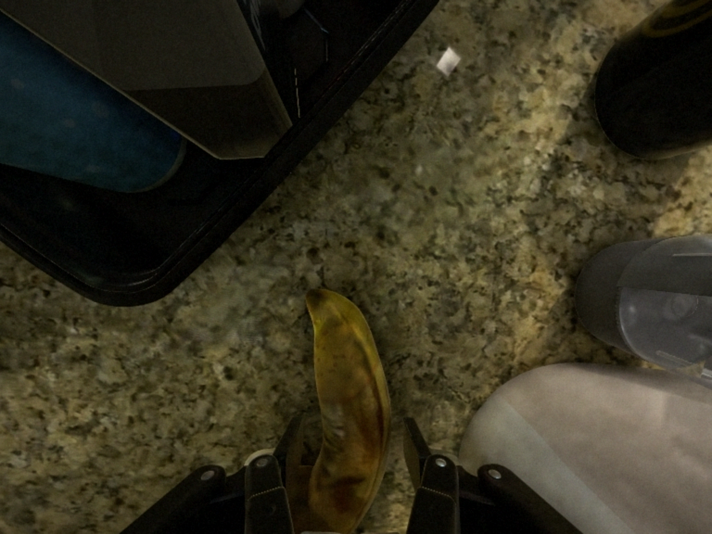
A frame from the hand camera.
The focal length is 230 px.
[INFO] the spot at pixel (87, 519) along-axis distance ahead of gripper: 0.022 meters
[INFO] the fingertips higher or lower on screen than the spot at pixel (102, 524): higher
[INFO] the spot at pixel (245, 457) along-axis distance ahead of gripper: 0.018 meters
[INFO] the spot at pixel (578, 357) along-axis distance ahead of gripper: 0.013 meters
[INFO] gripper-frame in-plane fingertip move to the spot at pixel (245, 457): left 0.073 meters, down 0.027 meters
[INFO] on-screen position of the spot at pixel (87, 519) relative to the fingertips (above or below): below
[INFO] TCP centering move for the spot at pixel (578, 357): right 0.156 meters, up 0.039 meters
